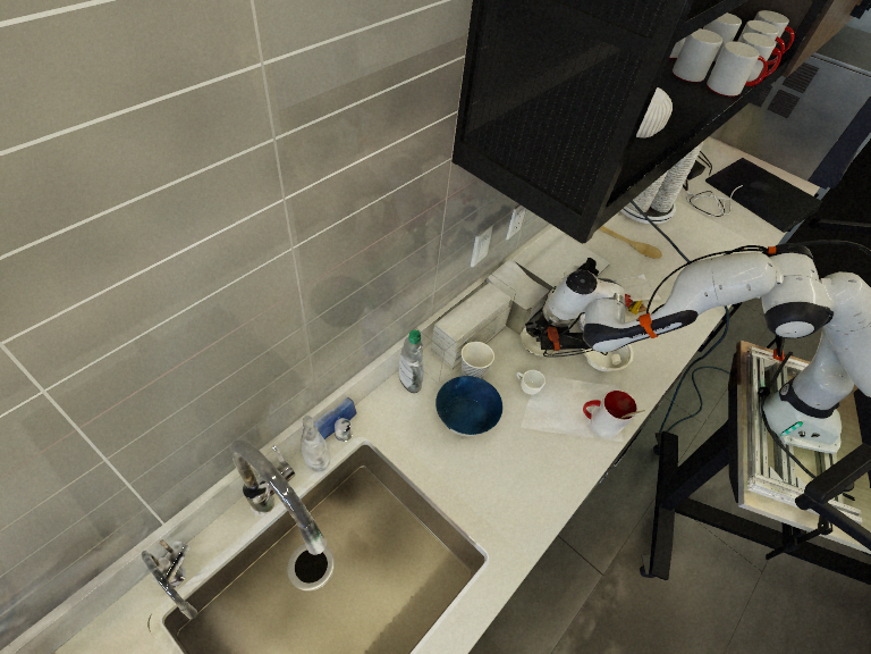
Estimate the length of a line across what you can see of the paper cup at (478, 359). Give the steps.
Real span ≈ 9.6 cm
Edges: (478, 342), (478, 376)
Span in the image = 376 − 342 = 34 px
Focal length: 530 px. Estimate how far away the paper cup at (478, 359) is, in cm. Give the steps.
Depth = focal length × real span ÷ span in the image = 530 × 9.6 ÷ 34 = 149.6 cm
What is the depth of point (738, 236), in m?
2.020
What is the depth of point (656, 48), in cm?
71.8
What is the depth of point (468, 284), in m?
1.572
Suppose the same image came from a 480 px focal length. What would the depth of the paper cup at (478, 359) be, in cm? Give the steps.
Depth = focal length × real span ÷ span in the image = 480 × 9.6 ÷ 34 = 135.5 cm
